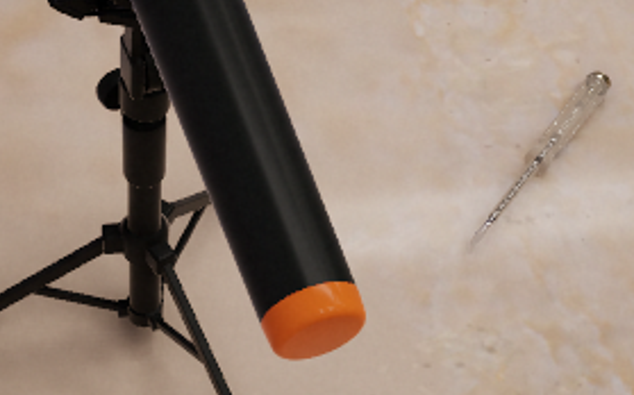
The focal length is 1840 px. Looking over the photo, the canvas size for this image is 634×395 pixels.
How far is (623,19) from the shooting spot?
103.1 centimetres

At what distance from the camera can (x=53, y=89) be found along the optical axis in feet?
3.179

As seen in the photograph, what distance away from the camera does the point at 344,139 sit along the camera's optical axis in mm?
962

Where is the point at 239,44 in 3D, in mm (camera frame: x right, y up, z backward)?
(-26, 52, -622)

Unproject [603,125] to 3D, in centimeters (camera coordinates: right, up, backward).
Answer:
(15.4, 3.8, -98.0)

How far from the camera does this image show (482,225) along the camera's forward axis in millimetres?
922

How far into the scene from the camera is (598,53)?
1.014 metres

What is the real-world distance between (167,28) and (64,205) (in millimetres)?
310

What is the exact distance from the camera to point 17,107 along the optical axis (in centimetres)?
95.9

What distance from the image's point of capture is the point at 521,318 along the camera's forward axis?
2.947 ft

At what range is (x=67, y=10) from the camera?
2.230 ft
